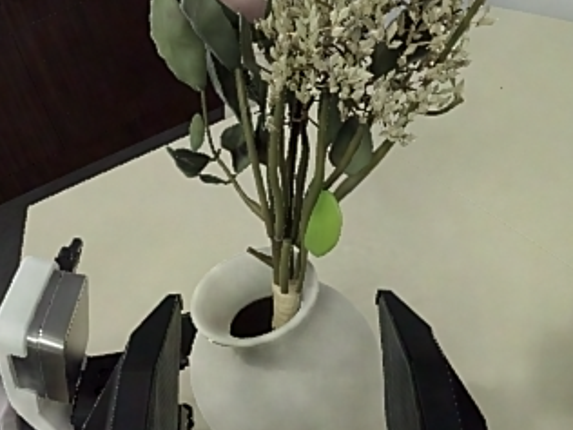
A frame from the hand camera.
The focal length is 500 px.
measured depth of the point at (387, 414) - 11.0 centimetres.
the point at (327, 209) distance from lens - 14.1 centimetres.
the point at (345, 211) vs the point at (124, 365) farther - The point at (345, 211).
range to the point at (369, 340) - 18.0 centimetres.
